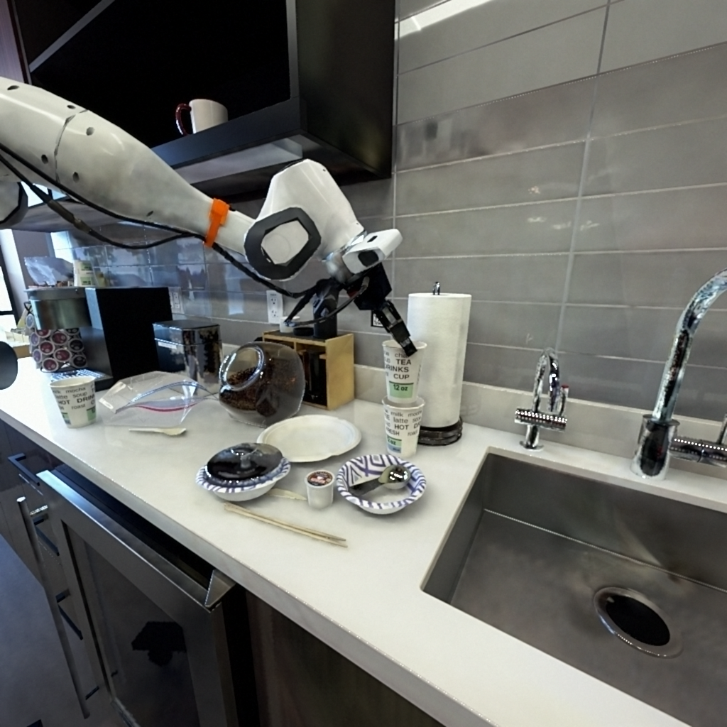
The 3D distance between the spot at pixel (62,405) and the metal paper towel holder near (426,430) comes to 864 mm.
Of the white plate near (345,436) and the spot at pixel (583,723), the camera is closer to the spot at pixel (583,723).
The camera is separated from the spot at pixel (420,196) by 816 mm.
The scene depth at the clear zip bag near (158,389) is 842 mm.
The metal paper towel holder near (426,430) appears at a camera distance of 741 mm.
The spot at pixel (457,131) appears at a camera distance of 744 mm.
